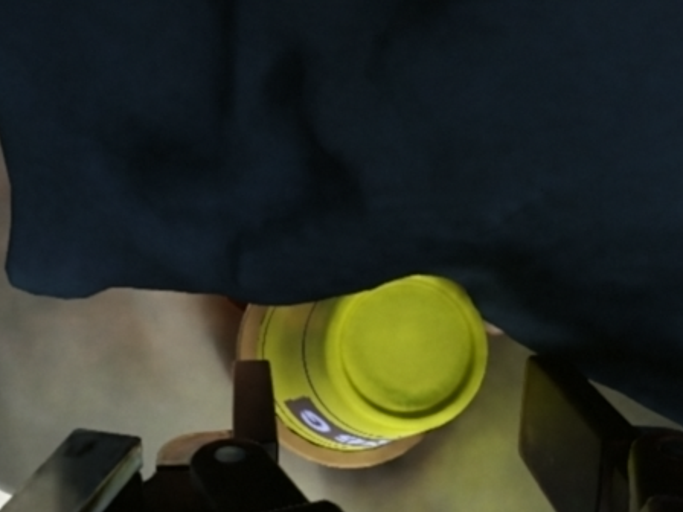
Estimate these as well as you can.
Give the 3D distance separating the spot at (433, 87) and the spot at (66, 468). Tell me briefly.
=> roughly 6.7 cm
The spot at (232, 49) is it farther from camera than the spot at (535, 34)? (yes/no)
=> yes
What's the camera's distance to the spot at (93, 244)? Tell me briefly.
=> Depth: 14.9 cm.
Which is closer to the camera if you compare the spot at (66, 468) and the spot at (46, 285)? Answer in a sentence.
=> The spot at (66, 468) is the nearer one.
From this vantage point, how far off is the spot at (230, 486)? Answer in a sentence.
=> That's 11.4 cm.
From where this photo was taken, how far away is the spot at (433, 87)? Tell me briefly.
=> Close to 10.5 cm.
